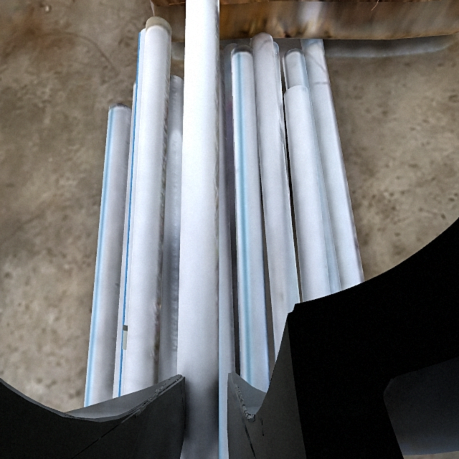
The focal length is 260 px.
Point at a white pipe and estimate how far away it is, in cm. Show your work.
Position in the image: (206, 249)
Opposite edges: (180, 229), (219, 229)
Size in pixels = 219 - 180 = 39 px
Physical size ≈ 1.6 cm
Depth = focal length · physical size / size in pixels = 260 · 1.6 / 39 = 10.7 cm
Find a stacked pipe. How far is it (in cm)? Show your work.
Position in the image: (253, 224)
Opposite edges: (236, 219), (261, 218)
Size in pixels = √((261 - 236)² + (219 - 218)²) = 25 px
Physical size ≈ 1.6 cm
Depth = focal length · physical size / size in pixels = 260 · 1.6 / 25 = 16.6 cm
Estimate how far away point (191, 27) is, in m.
0.12
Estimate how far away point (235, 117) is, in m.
0.17
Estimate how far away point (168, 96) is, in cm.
16.2
